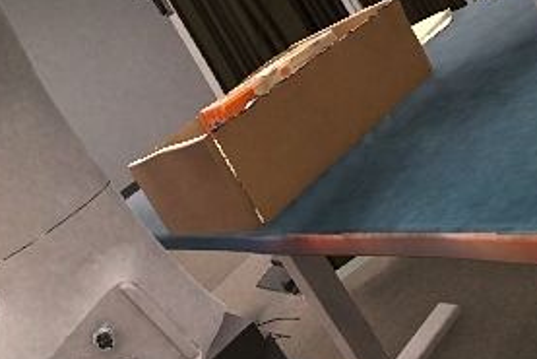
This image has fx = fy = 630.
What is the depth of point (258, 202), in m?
0.700
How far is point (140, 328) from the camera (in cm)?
43.3
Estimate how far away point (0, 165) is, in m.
0.406
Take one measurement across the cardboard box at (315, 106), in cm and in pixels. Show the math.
Real span ≈ 43.1 cm
Opposite edges: (162, 221), (414, 33)
Span in the image = √((414 − 162)² + (221 − 33)²) = 314 px
